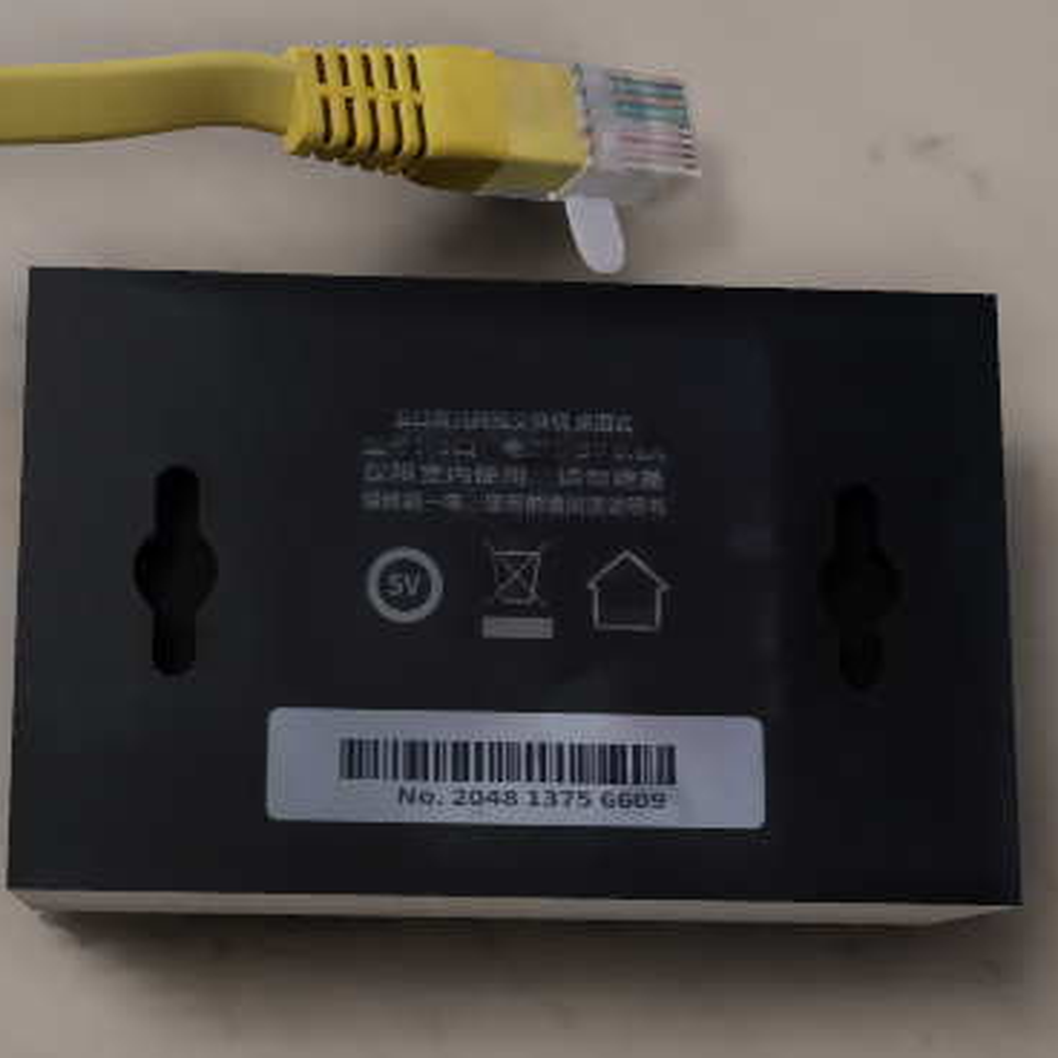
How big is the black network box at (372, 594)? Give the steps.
Real span ≈ 8.2 cm
Edges: (17, 588), (1008, 606)
Apparent span = √((1008 − 17)² + (606 − 588)²) = 991 px
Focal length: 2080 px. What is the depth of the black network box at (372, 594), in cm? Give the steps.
Distance = focal length × real span / apparent span = 2080 × 8.2 / 991 = 17.2 cm
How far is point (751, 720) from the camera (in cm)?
17.0
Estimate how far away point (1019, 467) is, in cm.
19.8
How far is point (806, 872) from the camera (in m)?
0.17
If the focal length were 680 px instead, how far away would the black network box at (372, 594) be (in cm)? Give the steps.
Distance = focal length × real span / apparent span = 680 × 8.2 / 991 = 5.6 cm
